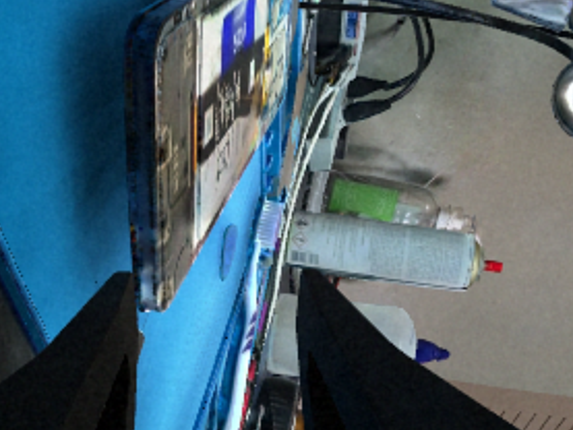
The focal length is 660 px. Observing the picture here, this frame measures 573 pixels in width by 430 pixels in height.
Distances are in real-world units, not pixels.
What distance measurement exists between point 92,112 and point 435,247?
429 mm

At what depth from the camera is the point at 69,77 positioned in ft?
0.447

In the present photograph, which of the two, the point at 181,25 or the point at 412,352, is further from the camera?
the point at 412,352

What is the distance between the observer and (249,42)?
19.5 centimetres

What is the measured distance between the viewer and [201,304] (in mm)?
298

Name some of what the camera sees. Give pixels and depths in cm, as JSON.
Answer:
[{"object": "phone", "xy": [178, 110], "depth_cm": 13.9}, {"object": "white aerosol can", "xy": [416, 249], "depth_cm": 54.2}]

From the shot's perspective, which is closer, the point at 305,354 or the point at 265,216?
the point at 305,354

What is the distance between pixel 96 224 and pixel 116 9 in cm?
5.6

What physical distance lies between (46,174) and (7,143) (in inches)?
0.73

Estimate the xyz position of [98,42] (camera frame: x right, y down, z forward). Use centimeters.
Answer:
(-4.4, -4.1, 14.7)

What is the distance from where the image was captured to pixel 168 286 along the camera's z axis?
0.154 meters

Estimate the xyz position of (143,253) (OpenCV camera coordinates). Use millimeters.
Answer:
(-32, 9, 144)

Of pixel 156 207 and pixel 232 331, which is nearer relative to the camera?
pixel 156 207

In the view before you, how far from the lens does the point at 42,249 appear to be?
138mm

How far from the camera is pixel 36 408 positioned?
0.065m

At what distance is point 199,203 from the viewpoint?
170 millimetres

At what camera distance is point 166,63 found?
4.96 inches

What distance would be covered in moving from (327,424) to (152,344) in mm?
141
